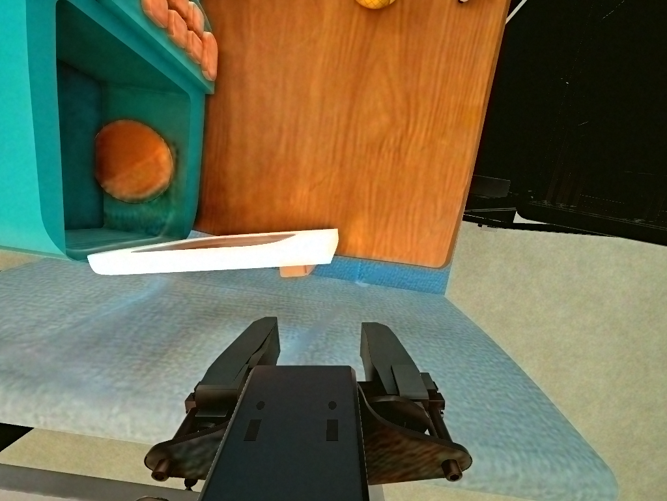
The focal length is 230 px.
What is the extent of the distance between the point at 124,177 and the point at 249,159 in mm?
125

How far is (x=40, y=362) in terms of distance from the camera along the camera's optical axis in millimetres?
202

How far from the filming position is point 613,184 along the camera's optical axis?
1.046 ft

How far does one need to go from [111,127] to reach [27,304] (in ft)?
0.728

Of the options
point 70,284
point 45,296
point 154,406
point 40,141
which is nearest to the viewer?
point 40,141

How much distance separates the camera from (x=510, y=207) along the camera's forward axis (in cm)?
38.0

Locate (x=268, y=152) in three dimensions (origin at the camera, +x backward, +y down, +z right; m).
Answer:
(-0.267, -0.111, -0.075)

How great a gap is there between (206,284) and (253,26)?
1.102ft

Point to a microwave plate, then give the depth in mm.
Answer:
(141, 162), 238 mm

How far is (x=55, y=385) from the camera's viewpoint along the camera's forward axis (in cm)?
18.7

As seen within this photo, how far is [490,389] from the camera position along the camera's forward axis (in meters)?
0.246

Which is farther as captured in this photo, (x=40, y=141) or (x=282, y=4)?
(x=282, y=4)

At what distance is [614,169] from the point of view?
0.859ft

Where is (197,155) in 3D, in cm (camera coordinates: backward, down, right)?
(-25.9, -10.5, -15.0)

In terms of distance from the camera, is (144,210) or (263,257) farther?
(144,210)

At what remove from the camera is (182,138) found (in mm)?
240

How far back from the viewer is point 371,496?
655 millimetres

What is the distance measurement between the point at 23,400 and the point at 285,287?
279mm
